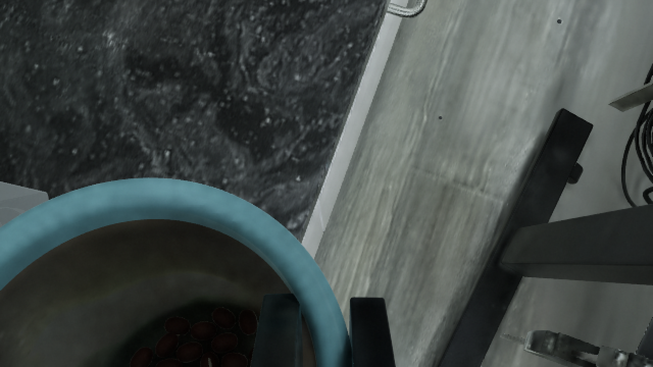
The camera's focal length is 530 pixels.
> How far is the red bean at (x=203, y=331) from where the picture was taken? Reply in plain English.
Approximately 16.6 cm.
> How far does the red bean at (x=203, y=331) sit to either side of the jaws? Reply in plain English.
That's 3.9 cm to the left.
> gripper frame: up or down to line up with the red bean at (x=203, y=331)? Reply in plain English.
Move the gripper down.
